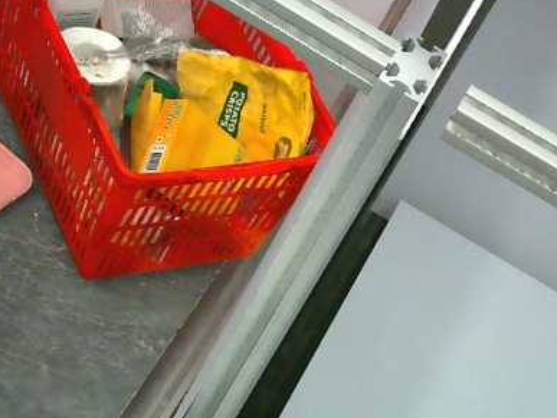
[request] Along the viewing direction, how far away is point (10, 287)? (in m) Reply in plain English.
[reply] Depth: 2.26 metres.
[request] Tell me the distance between point (10, 287) and point (550, 110). (in m) Reply in plain English.
[reply] Straight line: 0.74 metres.
[request] dist the red basket seen at (205, 247) to point (354, 361)? (in m) Reply in plain English.
[reply] About 0.24 metres, straight-line.
[request] Can you tell how far point (354, 361) is from the camera? (in m) Reply in plain English.
[reply] About 2.38 metres from the camera.
[request] Less than 4 metres from the camera: is that where the red basket seen at (205, 247) is?
[reply] Yes.
[request] Distance from camera to point (485, 310) minus distance to point (232, 3): what is it? (in m) Reply in plain English.
[reply] Around 1.32 metres deeper.
[request] How far off is point (271, 97) from point (232, 3)? (in m) Reply in plain English.
[reply] Around 1.14 metres.
